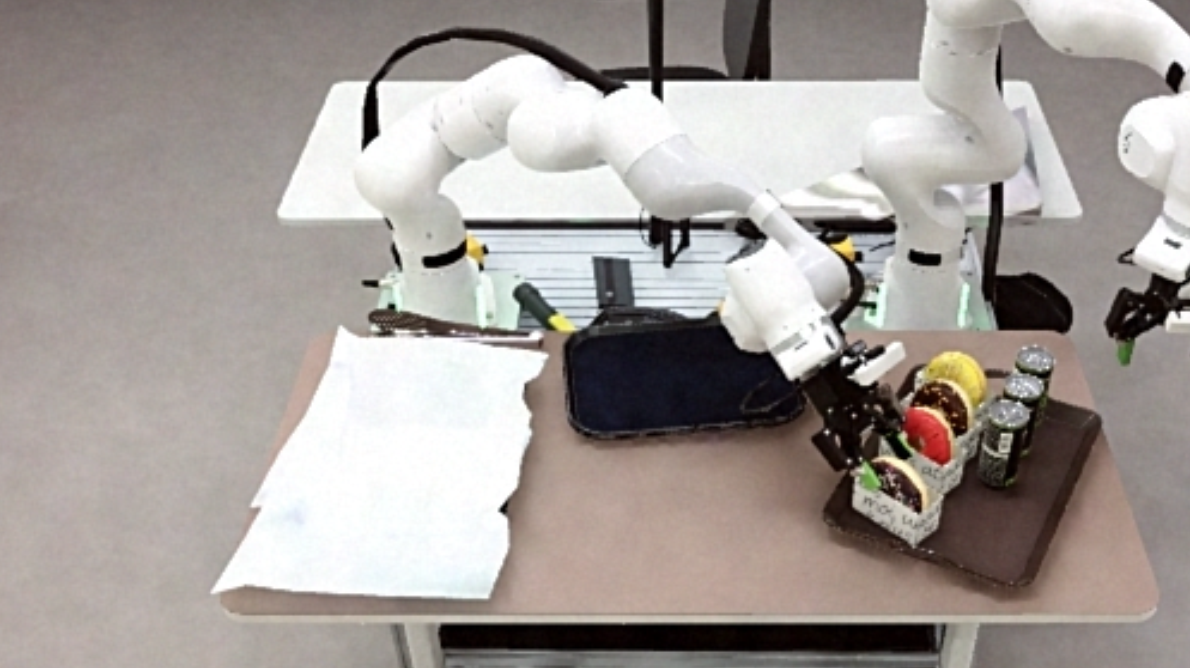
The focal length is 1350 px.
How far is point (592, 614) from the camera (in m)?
1.684
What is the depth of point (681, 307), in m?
2.435
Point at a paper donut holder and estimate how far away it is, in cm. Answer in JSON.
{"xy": [901, 525], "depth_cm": 176.4}
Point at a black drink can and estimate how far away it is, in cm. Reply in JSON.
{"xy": [999, 417], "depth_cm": 177.8}
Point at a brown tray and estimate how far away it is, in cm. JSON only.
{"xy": [980, 539], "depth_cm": 177.5}
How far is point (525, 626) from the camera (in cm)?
260.1
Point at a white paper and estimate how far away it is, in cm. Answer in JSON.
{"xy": [403, 434], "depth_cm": 192.2}
